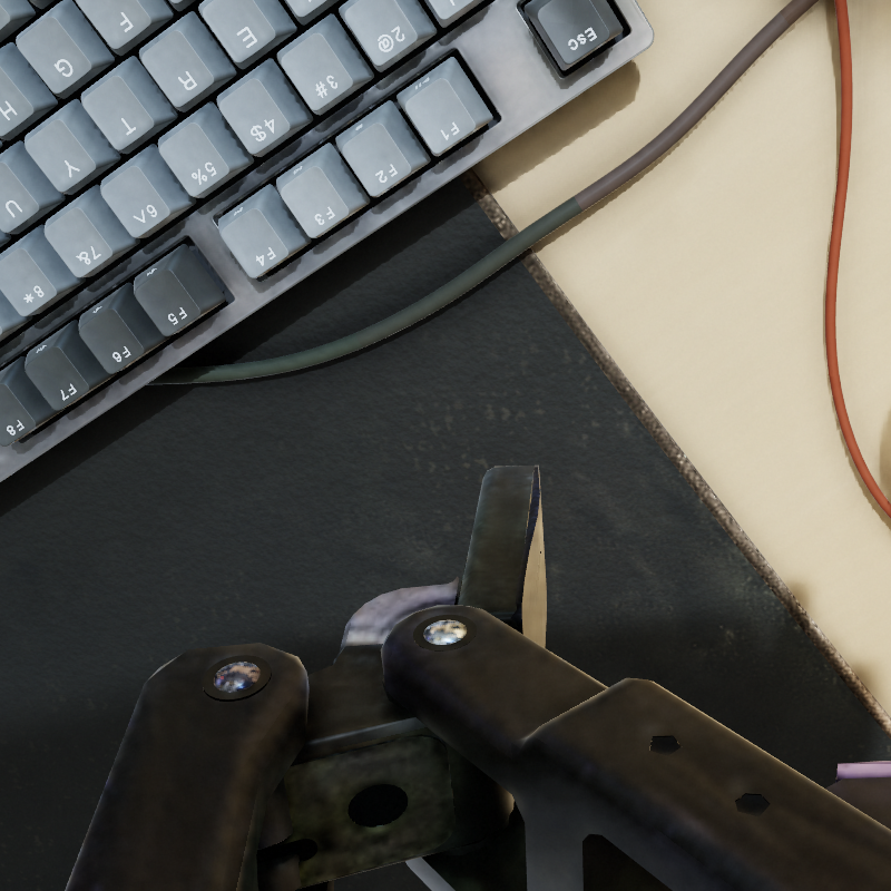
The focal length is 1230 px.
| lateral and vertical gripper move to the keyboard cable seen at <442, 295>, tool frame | 0.08 m left; 0.03 m down |
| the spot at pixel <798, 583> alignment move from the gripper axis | 0.03 m right; 0.12 m down |
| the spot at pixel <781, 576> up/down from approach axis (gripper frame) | 0.12 m down |
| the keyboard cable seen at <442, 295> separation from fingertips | 0.19 m |
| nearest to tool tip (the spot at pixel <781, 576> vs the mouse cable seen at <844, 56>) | the mouse cable seen at <844, 56> |
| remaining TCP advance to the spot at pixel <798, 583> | 0.18 m |
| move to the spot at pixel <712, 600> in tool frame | 0.00 m left; 0.13 m down; 0.18 m forward |
